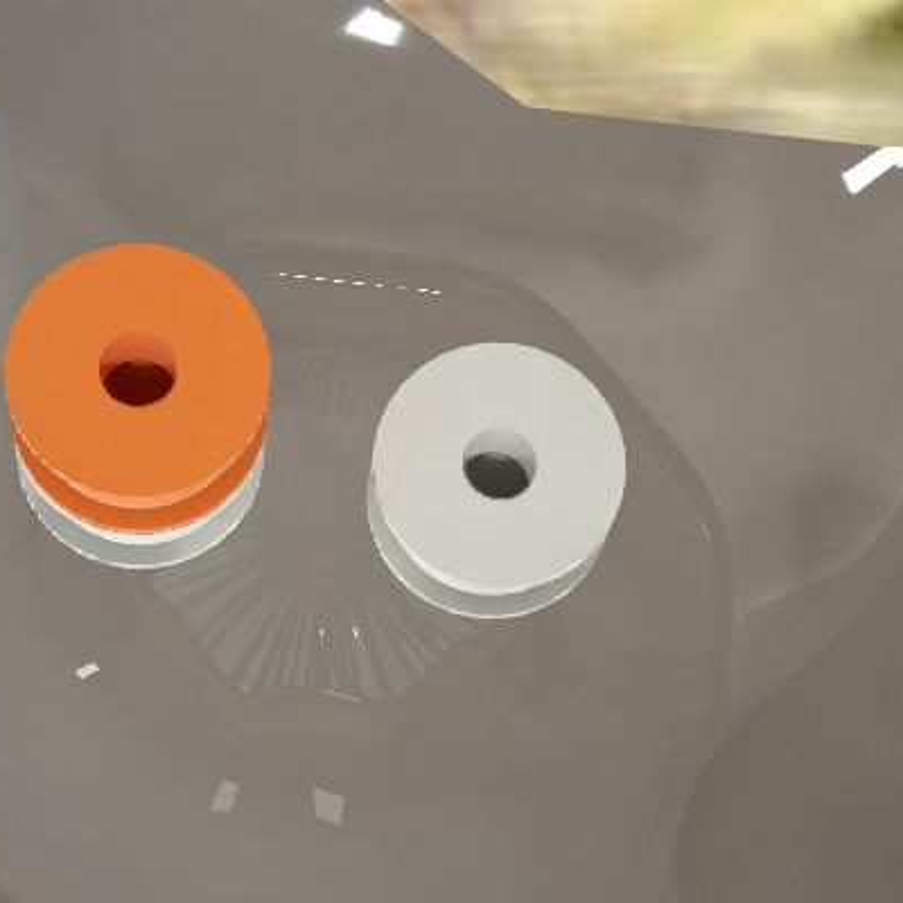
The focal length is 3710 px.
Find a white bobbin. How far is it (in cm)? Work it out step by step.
Position in the image: (454, 500)
Endpoints: (496, 343), (496, 617)
Apparent size = 617 - 343 = 274 px
Physical size: about 2.3 cm
Distance from the camera = focal length * physical size / apparent size = 3710 * 2.3 / 274 = 31.1 cm
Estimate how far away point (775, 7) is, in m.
0.10
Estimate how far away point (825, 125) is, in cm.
10.5
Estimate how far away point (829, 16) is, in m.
0.10
